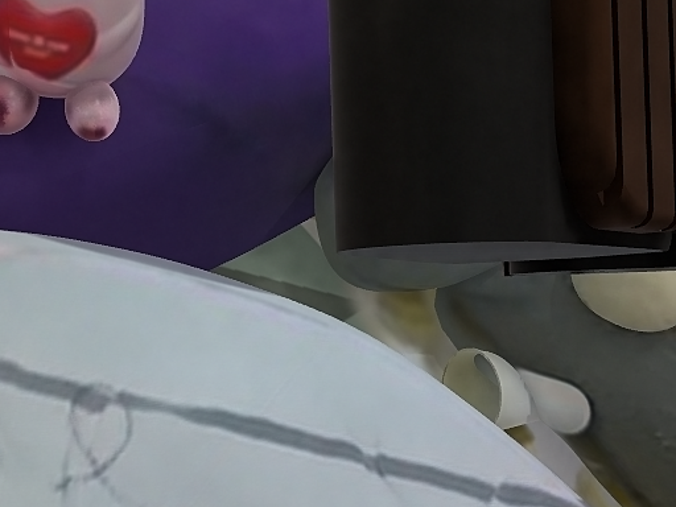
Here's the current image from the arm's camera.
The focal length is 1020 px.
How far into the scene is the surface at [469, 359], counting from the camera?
about 88.4 centimetres

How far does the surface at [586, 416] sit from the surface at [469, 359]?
about 11.2 centimetres

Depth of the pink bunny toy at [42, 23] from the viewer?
about 55.4 centimetres

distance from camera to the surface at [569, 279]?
about 82.0 centimetres

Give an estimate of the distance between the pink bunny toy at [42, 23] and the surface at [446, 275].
about 42.0 centimetres

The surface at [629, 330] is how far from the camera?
about 78.7 centimetres

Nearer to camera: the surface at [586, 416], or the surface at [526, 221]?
the surface at [526, 221]

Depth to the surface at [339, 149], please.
about 5.0 centimetres

